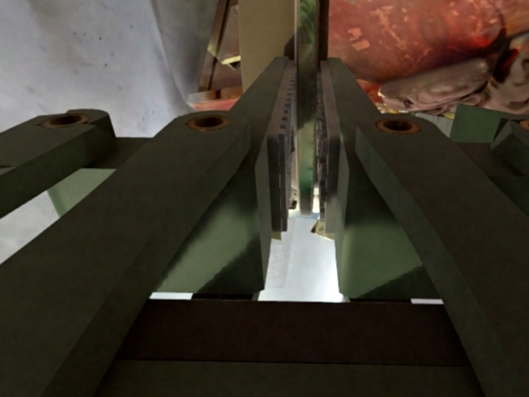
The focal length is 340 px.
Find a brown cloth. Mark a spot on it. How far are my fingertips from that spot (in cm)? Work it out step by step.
Where the fingertips would meet: at (307, 93), depth ≈ 11.8 cm
Brown cloth: at (407, 94), depth ≈ 48.6 cm
Ahead = object depth − fingertip depth = 48.6 − 11.8 = 36.8 cm
Right of the fingertips ≈ 14.7 cm
Down from the fingertips ≈ -10.7 cm
Total distance = √(ahead² + right² + down²) = √(36.8² + 14.7² + (-10.7)²) = 41.0 cm
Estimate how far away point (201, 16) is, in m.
0.777
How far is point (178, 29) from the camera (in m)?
0.723
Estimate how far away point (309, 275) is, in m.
1.303
